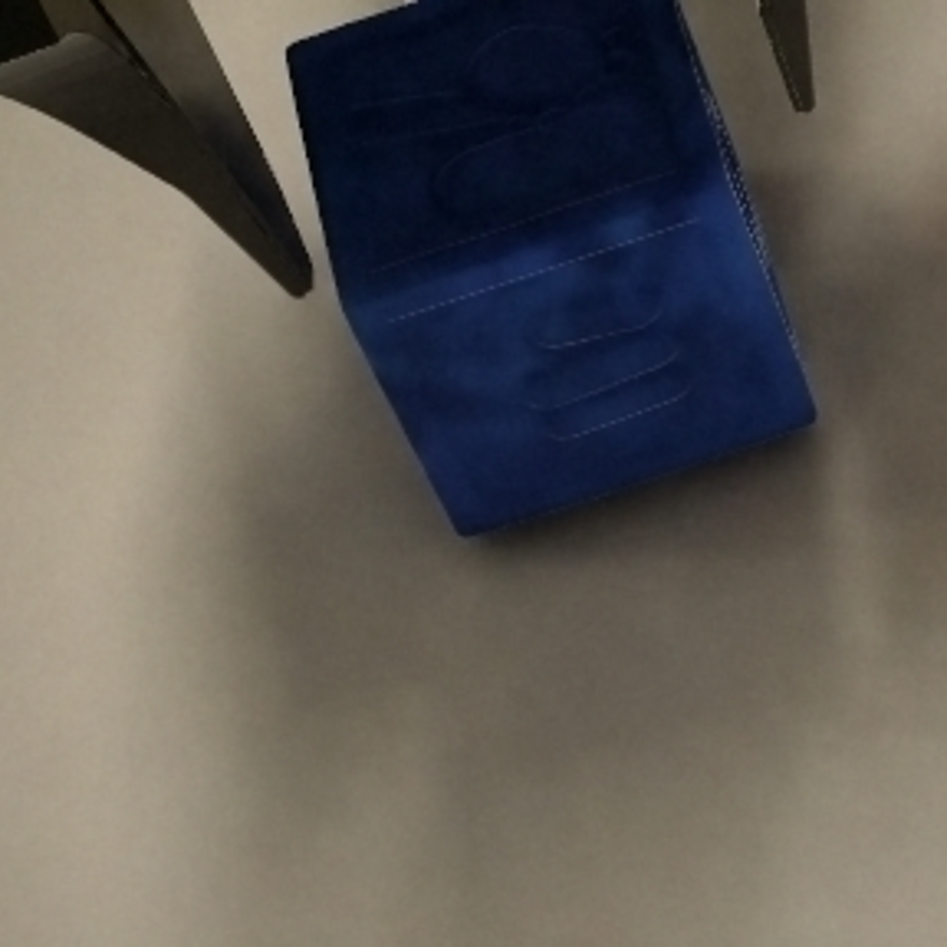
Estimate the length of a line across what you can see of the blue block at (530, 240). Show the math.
Physical size ~ 6.1 cm
Opposite edges: (338, 304), (742, 170)
Size in the image = sqrt((742 - 338)**2 + (304 - 170)**2) = 426 px
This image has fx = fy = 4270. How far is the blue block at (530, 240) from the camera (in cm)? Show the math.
Distance from the camera = focal length * physical size / size in the image = 4270 * 6.1 / 426 = 61.1 cm
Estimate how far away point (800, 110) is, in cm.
59.3
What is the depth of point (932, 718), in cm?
57.0
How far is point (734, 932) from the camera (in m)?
0.56
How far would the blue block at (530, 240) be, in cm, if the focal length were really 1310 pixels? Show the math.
Distance from the camera = focal length * physical size / size in the image = 1310 * 6.1 / 426 = 18.8 cm
